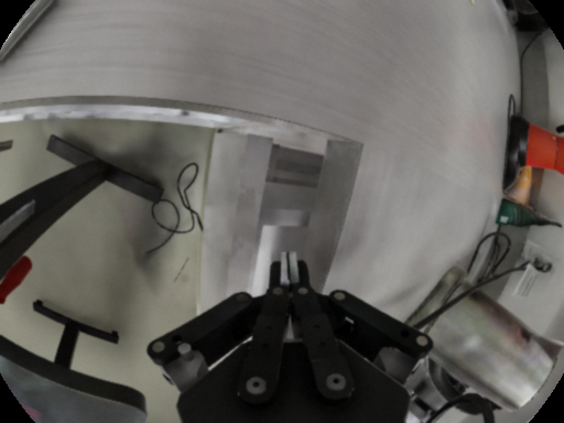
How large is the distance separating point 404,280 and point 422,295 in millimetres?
92

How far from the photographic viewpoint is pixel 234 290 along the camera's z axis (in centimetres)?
17.5

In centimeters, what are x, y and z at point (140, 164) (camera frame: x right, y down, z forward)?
(-61.4, -20.3, 82.4)

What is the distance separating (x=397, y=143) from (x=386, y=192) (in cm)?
3.6

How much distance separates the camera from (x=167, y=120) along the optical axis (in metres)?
0.731

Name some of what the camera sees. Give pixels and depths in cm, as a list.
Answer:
- black cable [464, 295]: 21.1 cm
- red moka pot [529, 156]: 25.0 cm

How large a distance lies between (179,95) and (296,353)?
0.380 ft

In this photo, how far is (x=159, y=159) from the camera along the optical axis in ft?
2.800

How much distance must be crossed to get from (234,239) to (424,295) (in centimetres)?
28.2

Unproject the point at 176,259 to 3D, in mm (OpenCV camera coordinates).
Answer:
(-534, 243, 1035)

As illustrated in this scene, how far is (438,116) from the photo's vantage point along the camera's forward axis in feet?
0.496

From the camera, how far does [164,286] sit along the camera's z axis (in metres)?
1.052

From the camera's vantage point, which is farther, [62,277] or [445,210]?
[62,277]

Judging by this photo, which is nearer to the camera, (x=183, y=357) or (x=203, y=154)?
(x=183, y=357)

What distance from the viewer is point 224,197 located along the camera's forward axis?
194 millimetres

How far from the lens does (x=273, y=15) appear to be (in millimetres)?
80

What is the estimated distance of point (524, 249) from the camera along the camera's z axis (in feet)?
1.123

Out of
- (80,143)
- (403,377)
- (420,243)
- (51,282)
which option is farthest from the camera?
(51,282)
